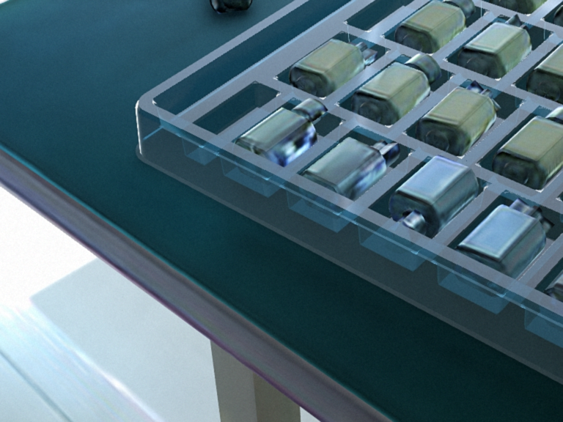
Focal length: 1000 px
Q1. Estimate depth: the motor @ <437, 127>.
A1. 35.4 cm

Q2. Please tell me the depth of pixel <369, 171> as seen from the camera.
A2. 33.8 cm

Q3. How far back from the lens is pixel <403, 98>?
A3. 37.0 cm

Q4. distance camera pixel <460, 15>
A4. 41.4 cm

